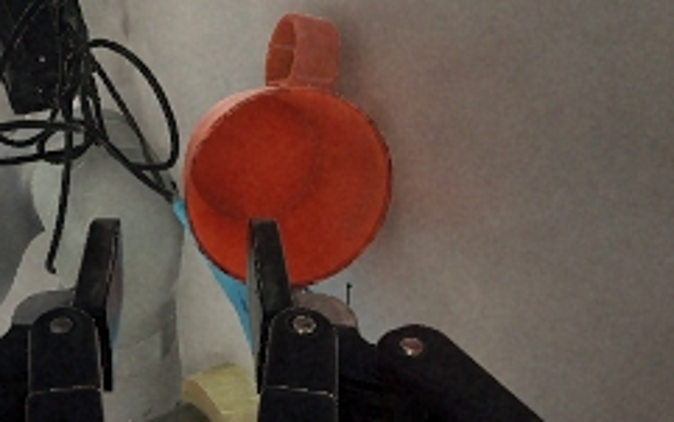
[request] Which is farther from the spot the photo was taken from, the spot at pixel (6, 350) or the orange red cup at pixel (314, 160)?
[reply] orange red cup at pixel (314, 160)
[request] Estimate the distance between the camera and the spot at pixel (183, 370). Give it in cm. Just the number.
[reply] 51.8
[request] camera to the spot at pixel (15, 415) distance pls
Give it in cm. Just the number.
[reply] 13.6
